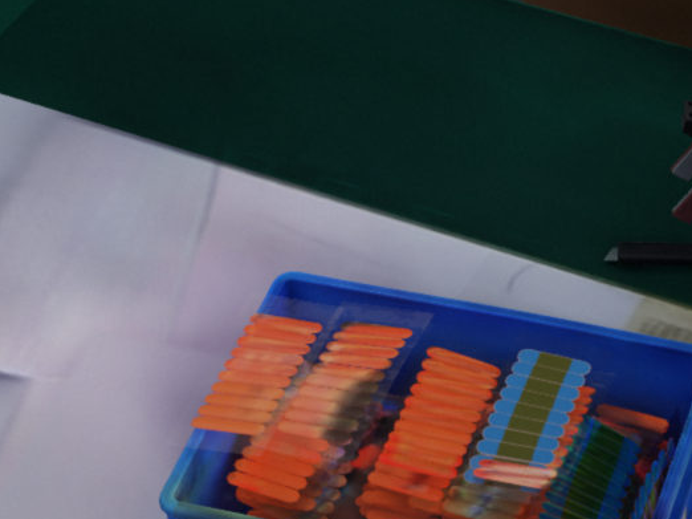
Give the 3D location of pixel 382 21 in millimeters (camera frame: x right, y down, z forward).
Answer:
(37, -242, 3018)

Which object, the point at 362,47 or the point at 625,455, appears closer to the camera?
the point at 625,455

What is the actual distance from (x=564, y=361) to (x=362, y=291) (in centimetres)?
20.1

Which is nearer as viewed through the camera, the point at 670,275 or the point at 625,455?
the point at 625,455

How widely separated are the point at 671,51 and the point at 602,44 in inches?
2.75

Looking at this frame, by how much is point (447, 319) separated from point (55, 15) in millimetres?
747

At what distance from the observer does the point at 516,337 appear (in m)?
2.48

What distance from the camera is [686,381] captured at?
2452 mm

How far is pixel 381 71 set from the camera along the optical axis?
2.96 m

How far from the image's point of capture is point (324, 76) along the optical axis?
2.96 m

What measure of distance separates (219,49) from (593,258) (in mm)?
493

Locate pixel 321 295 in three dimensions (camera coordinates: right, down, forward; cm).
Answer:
(-2.1, 3.1, 252.6)

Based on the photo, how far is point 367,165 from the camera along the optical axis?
9.354 ft

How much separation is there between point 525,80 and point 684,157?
0.985 ft

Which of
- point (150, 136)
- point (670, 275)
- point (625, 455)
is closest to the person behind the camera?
point (625, 455)

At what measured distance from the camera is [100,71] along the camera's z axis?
2985 mm

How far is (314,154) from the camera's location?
2.87 meters

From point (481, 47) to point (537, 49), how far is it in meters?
0.06

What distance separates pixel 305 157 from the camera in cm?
286.6

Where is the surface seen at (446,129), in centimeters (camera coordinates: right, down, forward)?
(9.8, -12.7, 288.4)

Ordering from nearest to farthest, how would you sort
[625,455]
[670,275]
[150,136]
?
1. [625,455]
2. [670,275]
3. [150,136]

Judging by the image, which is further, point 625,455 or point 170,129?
point 170,129

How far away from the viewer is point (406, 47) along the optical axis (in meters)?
2.98
